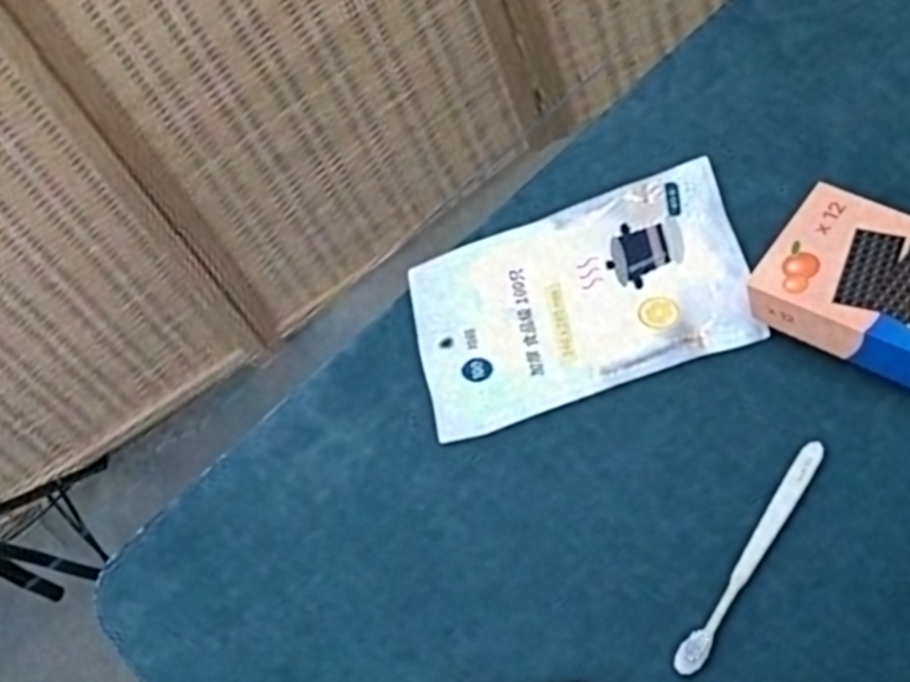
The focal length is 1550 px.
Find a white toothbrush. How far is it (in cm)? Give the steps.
Location: (696, 653)
Edges: (680, 673), (818, 442)
Size in the image = √((818 − 680)² + (673 − 442)²) = 269 px
Actual size ≈ 19.5 cm
Distance = focal length × actual size ÷ size in the image = 1550 × 19.5 ÷ 269 = 112.4 cm
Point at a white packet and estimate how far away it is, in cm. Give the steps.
Location: (483, 352)
Edges: (420, 354), (738, 246)
Size in the image = √((738 − 420)² + (354 − 246)²) = 336 px
Actual size ≈ 25.8 cm
Distance = focal length × actual size ÷ size in the image = 1550 × 25.8 ÷ 336 = 119.0 cm
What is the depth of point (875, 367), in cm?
110.9
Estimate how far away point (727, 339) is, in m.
1.17
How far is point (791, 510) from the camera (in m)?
1.10
